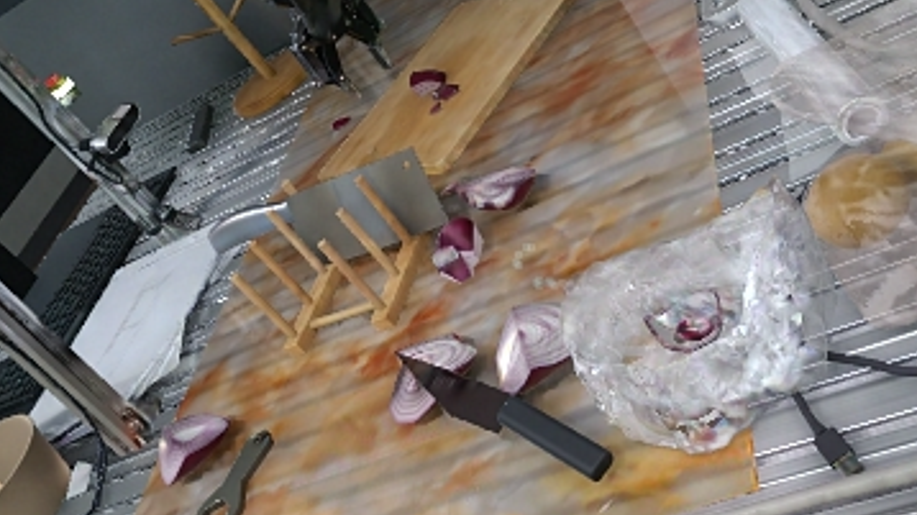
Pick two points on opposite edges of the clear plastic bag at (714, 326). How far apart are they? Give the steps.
Actual span ~ 17.5 cm
Edges: (587, 389), (829, 271)
Apparent span = sqrt((829 - 587)**2 + (389 - 271)**2) = 269 px
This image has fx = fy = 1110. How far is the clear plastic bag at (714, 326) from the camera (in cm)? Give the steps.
Distance from the camera = focal length * actual span / apparent span = 1110 * 17.5 / 269 = 72.2 cm
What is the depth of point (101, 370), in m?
1.28
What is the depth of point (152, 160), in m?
1.83
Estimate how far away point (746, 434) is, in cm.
68.2
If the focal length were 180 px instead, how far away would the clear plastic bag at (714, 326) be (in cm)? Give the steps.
Distance from the camera = focal length * actual span / apparent span = 180 * 17.5 / 269 = 11.7 cm
